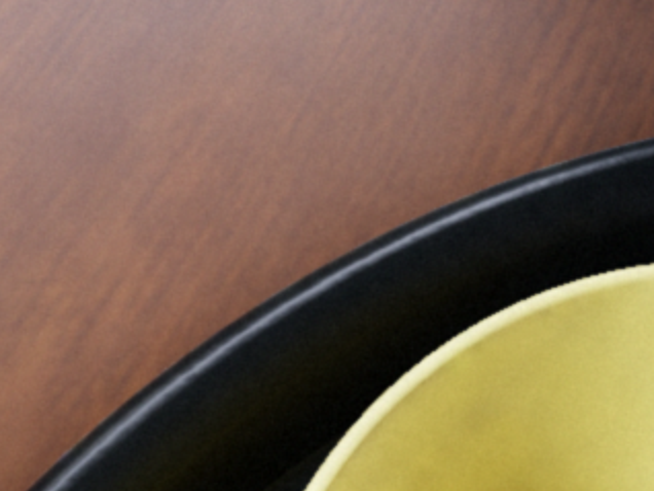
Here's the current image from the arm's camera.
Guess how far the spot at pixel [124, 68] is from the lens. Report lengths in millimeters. In camera coordinates, the spot at pixel [124, 68] has a depth of 253 millimeters.
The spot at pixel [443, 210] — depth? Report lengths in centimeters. Seen from the camera, the spot at pixel [443, 210] lies at a depth of 22.5 centimeters.
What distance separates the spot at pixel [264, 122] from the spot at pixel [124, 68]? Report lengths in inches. Taking depth into account, the spot at pixel [264, 122] and the spot at pixel [124, 68] are 0.8 inches apart.
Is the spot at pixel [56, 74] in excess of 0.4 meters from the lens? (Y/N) N
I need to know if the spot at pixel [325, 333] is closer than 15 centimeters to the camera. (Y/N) N
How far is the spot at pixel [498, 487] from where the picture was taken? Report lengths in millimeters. Seen from the camera, the spot at pixel [498, 487] lies at a depth of 214 millimeters.
